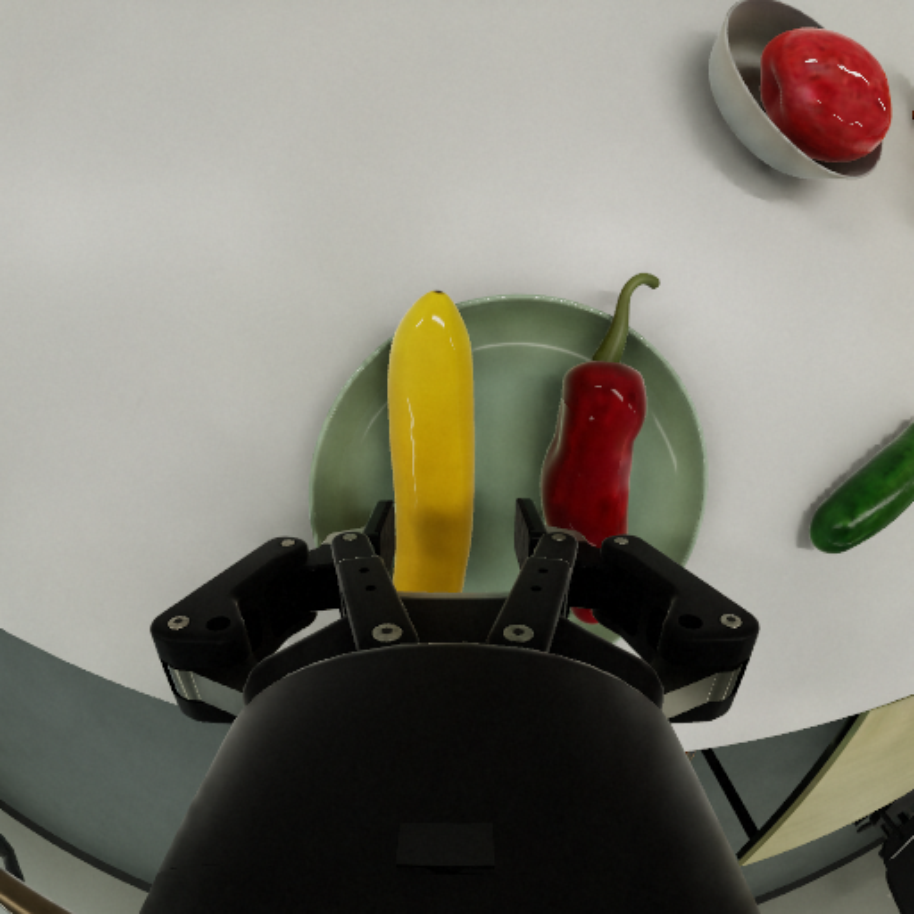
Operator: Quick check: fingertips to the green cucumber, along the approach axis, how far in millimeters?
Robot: 18 mm
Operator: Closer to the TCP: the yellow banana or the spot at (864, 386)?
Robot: The yellow banana
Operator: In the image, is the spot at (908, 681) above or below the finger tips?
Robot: Below
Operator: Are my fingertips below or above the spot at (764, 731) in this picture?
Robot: Above
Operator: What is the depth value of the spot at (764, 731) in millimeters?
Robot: 298 mm
